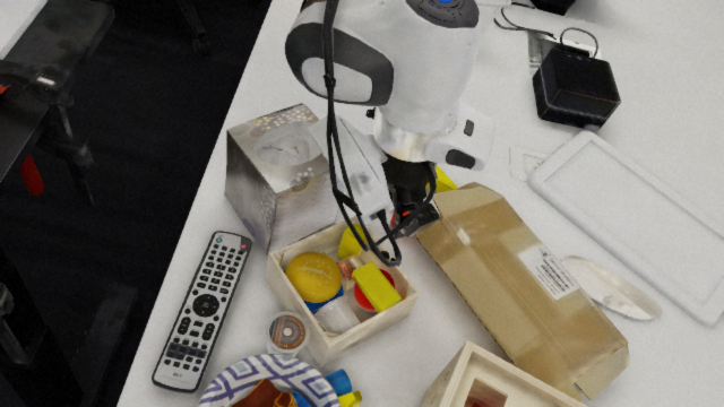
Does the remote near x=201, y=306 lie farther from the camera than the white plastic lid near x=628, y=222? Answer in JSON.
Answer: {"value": false}
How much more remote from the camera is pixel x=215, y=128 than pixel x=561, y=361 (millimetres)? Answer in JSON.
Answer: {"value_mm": 1204}
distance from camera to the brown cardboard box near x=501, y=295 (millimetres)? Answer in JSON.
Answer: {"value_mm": 709}
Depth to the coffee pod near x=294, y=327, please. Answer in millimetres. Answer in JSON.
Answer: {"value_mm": 641}
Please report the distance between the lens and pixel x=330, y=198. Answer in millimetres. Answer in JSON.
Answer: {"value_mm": 736}
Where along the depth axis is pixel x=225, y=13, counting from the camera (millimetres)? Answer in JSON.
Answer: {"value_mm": 2243}
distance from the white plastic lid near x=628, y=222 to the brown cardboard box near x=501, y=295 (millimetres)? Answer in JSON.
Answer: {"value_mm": 323}
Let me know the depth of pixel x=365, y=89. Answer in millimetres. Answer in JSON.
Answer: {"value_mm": 532}
